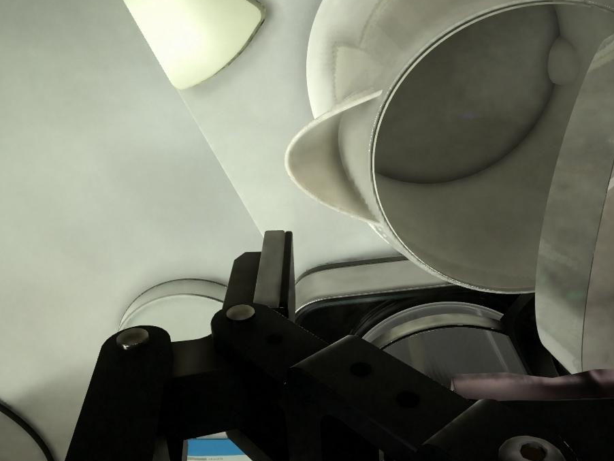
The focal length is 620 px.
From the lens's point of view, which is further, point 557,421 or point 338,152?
point 338,152

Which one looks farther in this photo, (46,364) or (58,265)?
(46,364)

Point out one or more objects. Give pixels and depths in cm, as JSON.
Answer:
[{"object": "desk cable", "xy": [7, 412], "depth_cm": 67.6}]

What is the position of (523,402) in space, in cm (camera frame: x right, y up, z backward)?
(3.2, -2.5, -9.1)

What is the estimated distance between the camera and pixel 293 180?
225mm

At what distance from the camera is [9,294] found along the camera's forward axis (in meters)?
0.623

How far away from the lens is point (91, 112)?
545mm

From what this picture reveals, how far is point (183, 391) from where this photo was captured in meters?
0.106

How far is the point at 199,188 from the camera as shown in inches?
22.53

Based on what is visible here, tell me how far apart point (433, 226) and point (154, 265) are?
0.348 m

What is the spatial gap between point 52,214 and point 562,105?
0.452 m

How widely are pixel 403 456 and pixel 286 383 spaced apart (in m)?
0.023

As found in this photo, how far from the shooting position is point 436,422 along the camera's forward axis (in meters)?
0.078

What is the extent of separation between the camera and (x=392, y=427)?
7.8 centimetres

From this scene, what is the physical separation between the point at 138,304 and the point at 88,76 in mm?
216

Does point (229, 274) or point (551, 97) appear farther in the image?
point (229, 274)

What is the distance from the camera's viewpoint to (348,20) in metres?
0.264

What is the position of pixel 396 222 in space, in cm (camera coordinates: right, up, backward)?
(4.6, 0.4, -32.0)
